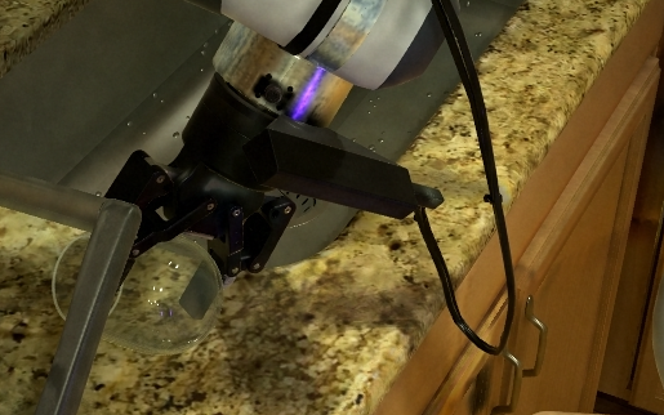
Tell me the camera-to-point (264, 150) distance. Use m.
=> approx. 1.0m
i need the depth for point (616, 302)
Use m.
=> approx. 2.3m
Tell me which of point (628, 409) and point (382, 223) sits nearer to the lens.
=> point (382, 223)
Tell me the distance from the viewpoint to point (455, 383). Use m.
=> approx. 1.5m
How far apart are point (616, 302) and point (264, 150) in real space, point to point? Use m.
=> approx. 1.3m
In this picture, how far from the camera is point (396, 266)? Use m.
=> approx. 1.3m
